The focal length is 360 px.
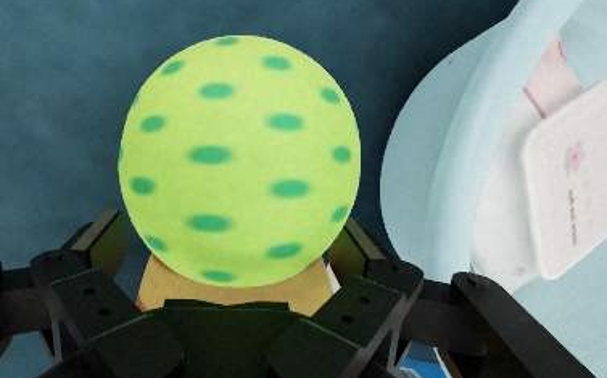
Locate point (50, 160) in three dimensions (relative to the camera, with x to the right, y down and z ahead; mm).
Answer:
(-129, -15, 156)

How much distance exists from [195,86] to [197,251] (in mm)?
49

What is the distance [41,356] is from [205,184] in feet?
0.577

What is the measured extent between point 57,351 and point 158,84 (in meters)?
0.080

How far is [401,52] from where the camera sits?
0.735 ft

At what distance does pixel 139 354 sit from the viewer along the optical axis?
0.057 meters

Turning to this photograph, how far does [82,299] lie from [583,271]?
12.73 inches

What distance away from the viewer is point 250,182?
9.7 centimetres

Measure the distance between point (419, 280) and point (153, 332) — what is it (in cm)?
7.4

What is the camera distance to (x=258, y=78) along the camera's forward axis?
0.105m

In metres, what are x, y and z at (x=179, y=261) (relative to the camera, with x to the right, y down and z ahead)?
(-0.041, 0.022, 0.107)

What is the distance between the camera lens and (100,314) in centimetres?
6.9

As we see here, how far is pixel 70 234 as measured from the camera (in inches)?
6.68

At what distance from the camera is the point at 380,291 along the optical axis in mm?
92

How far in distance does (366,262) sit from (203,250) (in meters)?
0.051

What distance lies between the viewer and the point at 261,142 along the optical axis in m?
0.100

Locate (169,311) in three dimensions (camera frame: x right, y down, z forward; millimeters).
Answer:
(-33, 28, 81)

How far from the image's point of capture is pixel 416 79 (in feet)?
0.766
